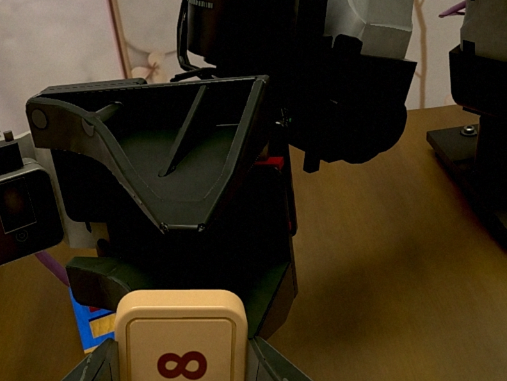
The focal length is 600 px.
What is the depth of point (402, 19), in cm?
33.9
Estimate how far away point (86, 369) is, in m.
0.102
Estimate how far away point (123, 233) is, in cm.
28.3
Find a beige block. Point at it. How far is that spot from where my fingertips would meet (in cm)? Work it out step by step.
Where the fingertips would meet: pixel (181, 331), depth ≈ 12.7 cm
Beige block: pixel (200, 360), depth ≈ 12.7 cm
Ahead = object depth − fingertip depth = 12.7 − 12.7 = 0.0 cm
Right of the fingertips ≈ 0.4 cm
Down from the fingertips ≈ 0.6 cm
Distance = √(ahead² + right² + down²) = √(0.0² + 0.4² + 0.6²) = 0.7 cm
